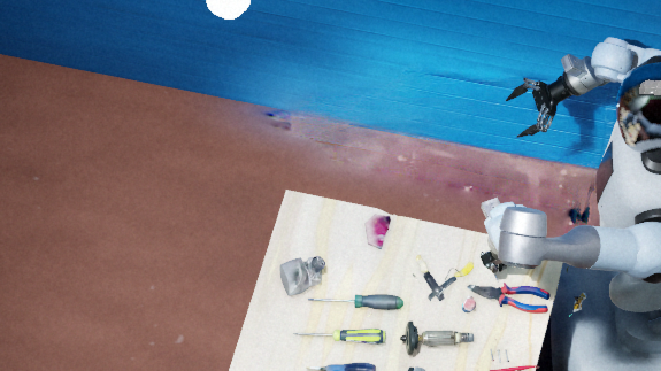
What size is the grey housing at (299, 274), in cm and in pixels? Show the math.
True size ≈ 10.6 cm
Edge pixels: (281, 281), (324, 267)
Size in pixels = √((324 − 281)² + (281 − 267)²) = 45 px
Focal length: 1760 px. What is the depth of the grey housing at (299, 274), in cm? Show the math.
Depth = focal length × true size ÷ size in pixels = 1760 × 10.6 ÷ 45 = 414.6 cm
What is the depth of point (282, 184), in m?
4.872
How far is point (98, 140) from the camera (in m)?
4.963
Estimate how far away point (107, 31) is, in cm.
484.6
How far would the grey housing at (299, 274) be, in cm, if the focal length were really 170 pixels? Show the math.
Depth = focal length × true size ÷ size in pixels = 170 × 10.6 ÷ 45 = 40.0 cm
